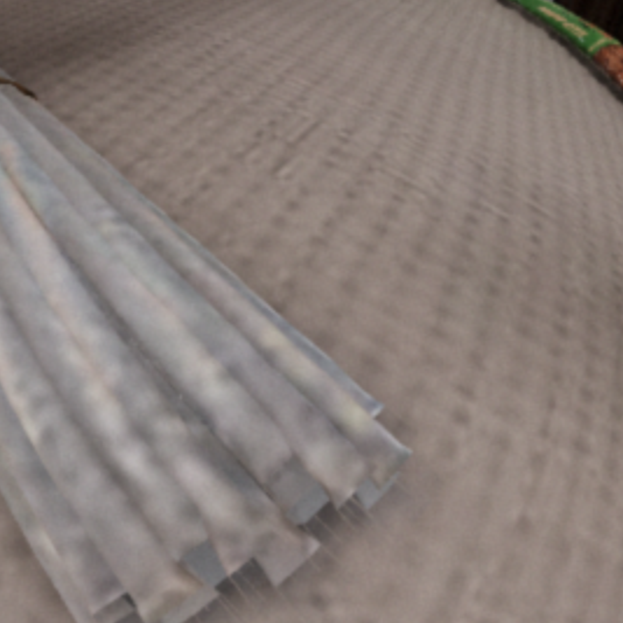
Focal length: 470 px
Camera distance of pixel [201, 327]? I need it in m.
~0.075 m
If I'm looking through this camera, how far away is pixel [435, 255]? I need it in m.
~0.125 m
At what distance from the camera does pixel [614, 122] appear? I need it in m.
~0.228 m
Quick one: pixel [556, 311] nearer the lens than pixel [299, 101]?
yes
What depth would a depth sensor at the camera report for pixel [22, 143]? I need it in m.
~0.092 m
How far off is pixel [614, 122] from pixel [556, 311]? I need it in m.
~0.187 m
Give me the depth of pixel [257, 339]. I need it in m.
~0.084 m
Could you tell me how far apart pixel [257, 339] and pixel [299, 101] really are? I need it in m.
~0.108 m
